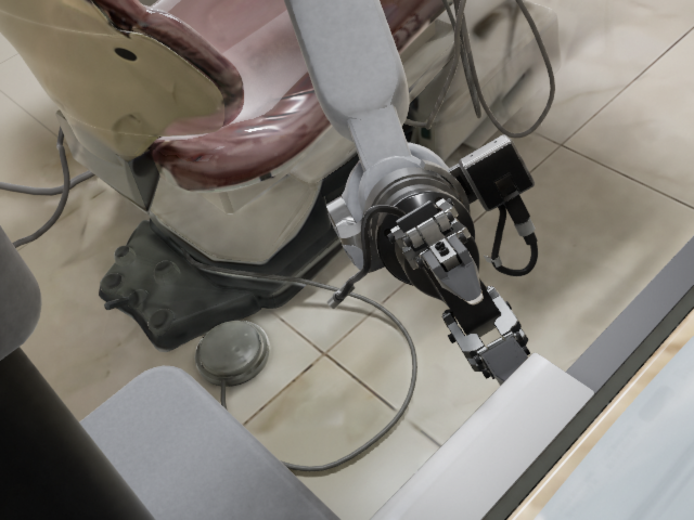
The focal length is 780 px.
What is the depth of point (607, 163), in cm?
173.5
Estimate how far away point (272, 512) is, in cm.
102.7
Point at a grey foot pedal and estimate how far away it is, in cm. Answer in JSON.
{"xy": [242, 362], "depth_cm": 147.1}
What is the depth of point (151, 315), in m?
1.552
